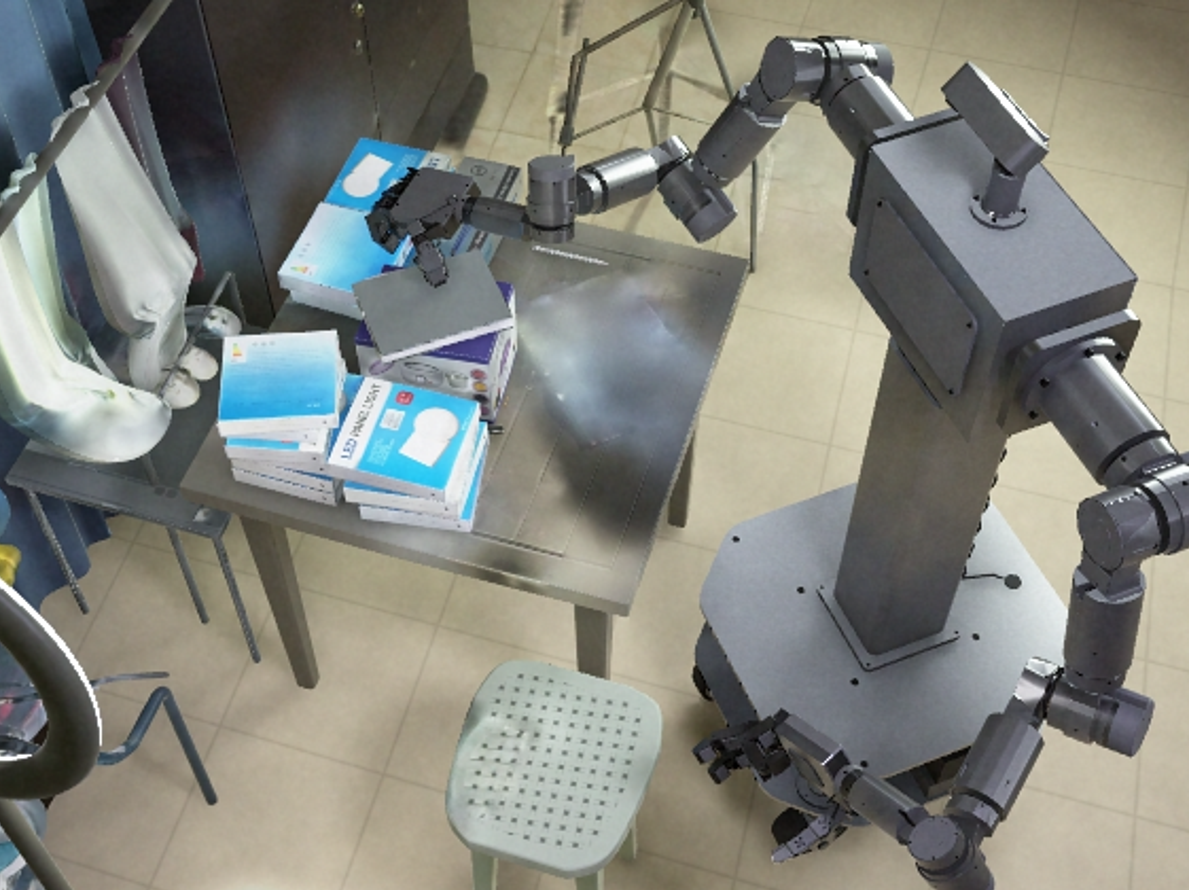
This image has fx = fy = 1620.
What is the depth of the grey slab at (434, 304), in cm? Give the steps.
Real size: about 20.9 cm
Edges: (366, 324), (497, 286)
Size in the image = sqrt((497 - 366)^2 + (324 - 286)^2) = 136 px
Depth = focal length * real size / size in the image = 1620 * 20.9 / 136 = 249.0 cm
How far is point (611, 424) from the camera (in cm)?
254.4
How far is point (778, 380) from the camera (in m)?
3.481
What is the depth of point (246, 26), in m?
2.812
